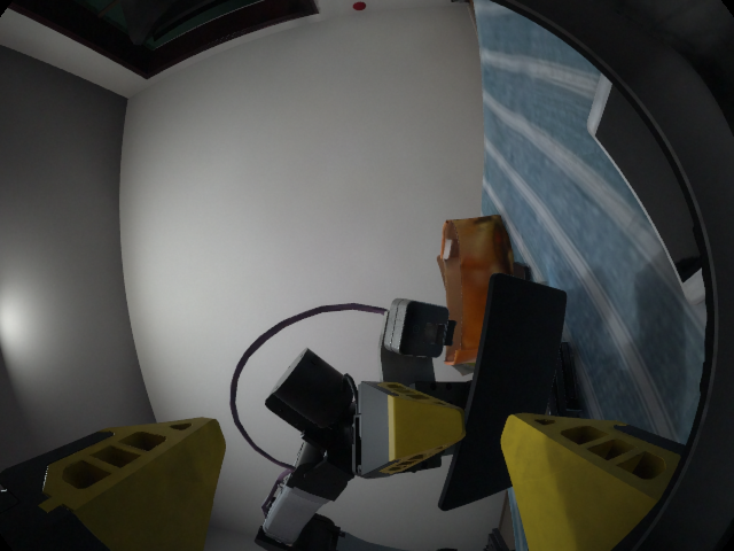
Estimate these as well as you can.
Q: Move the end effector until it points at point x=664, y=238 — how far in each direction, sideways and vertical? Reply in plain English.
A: Go 6.7 inches right and 2.4 inches up.
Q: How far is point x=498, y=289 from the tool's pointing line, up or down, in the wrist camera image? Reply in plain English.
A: Move 1.1 inches up.
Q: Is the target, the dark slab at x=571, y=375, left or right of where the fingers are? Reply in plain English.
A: Right, I think.
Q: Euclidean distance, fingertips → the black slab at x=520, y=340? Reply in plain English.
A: My estimate: 4.0 inches.
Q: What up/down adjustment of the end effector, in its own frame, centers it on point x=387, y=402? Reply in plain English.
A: You'd move 1.3 inches down.
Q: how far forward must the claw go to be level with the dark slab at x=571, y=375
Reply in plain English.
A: It's 5.2 inches.
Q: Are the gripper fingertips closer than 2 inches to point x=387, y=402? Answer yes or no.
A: No.
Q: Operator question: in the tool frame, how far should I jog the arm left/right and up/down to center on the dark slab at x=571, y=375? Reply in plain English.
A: Move 8.0 inches right and 3.4 inches down.
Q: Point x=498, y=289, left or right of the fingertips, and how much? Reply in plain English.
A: 2.5 inches right, more or less.
